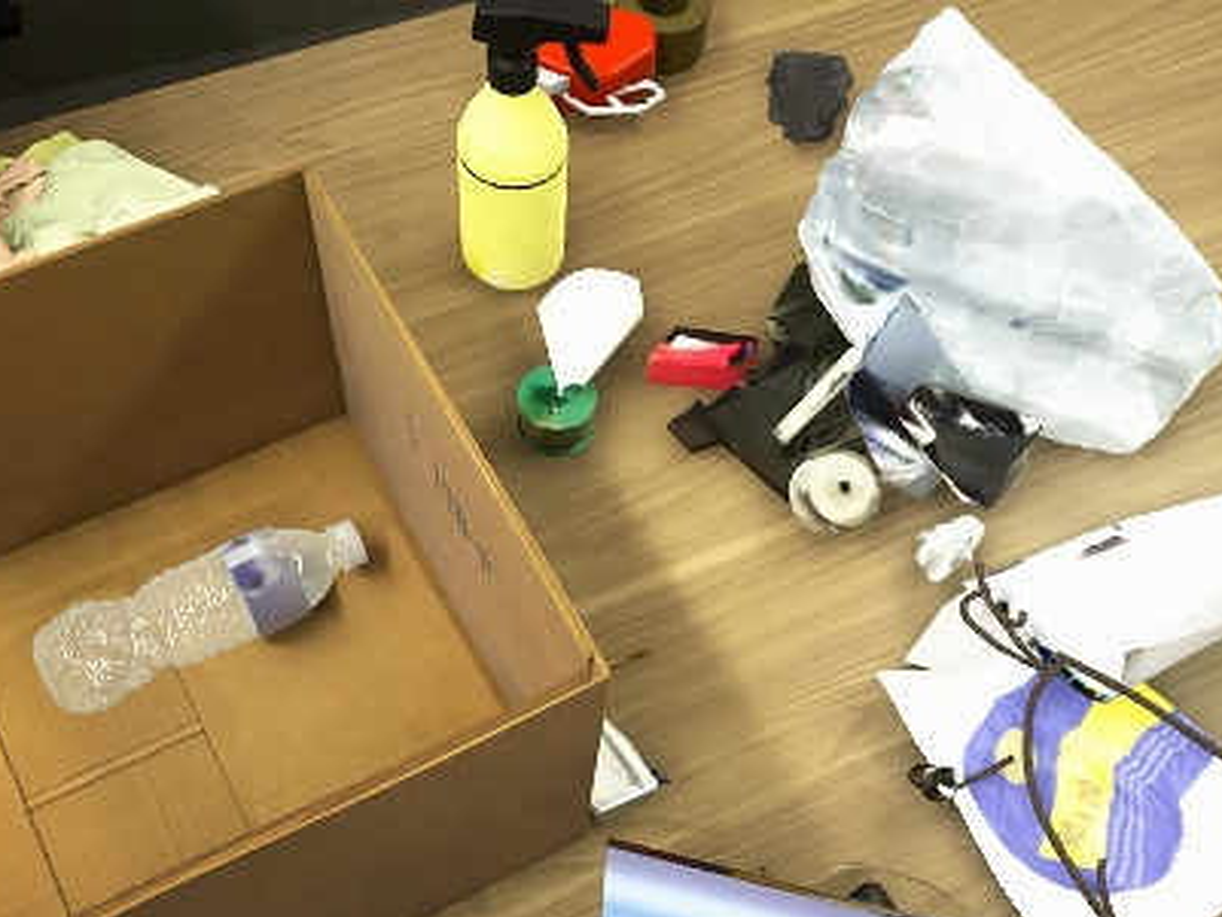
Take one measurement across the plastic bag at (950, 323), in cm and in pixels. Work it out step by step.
Real size ≈ 23.7 cm
Edge pixels: (856, 422), (1109, 158)
Size in pixels = √((1109 − 856)² + (422 − 158)²) = 366 px
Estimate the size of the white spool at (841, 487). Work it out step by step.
Real size ≈ 6.1 cm
Edge pixels: (792, 509), (873, 474)
Size in pixels = √((873 − 792)² + (509 − 474)²) = 88 px
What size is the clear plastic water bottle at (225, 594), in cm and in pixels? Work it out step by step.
Real size ≈ 19.5 cm
Edge pixels: (43, 679), (341, 541)
Size in pixels = √((341 − 43)² + (679 − 541)²) = 328 px
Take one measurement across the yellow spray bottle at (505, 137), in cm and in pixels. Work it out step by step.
Real size ≈ 7.5 cm
Edge pixels: (457, 129), (566, 147)
Size in pixels = √((566 − 457)² + (147 − 129)²) = 110 px
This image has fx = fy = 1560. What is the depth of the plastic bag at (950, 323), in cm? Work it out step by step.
Depth = focal length × real size ÷ size in pixels = 1560 × 23.7 ÷ 366 = 101.0 cm
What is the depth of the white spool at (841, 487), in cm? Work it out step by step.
Depth = focal length × real size ÷ size in pixels = 1560 × 6.1 ÷ 88 = 108.1 cm
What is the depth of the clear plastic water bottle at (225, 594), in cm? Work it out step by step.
Depth = focal length × real size ÷ size in pixels = 1560 × 19.5 ÷ 328 = 92.7 cm
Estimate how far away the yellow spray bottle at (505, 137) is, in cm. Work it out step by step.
Depth = focal length × real size ÷ size in pixels = 1560 × 7.5 ÷ 110 = 106.4 cm
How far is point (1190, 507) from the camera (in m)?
1.14
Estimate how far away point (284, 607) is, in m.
0.98
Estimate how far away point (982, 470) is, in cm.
107.9
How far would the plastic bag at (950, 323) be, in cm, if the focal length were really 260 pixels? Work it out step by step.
Depth = focal length × real size ÷ size in pixels = 260 × 23.7 ÷ 366 = 16.8 cm
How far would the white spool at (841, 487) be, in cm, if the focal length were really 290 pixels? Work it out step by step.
Depth = focal length × real size ÷ size in pixels = 290 × 6.1 ÷ 88 = 20.1 cm
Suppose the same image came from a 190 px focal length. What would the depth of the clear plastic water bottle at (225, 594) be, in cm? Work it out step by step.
Depth = focal length × real size ÷ size in pixels = 190 × 19.5 ÷ 328 = 11.3 cm
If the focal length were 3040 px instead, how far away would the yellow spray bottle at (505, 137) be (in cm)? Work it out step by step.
Depth = focal length × real size ÷ size in pixels = 3040 × 7.5 ÷ 110 = 207.3 cm
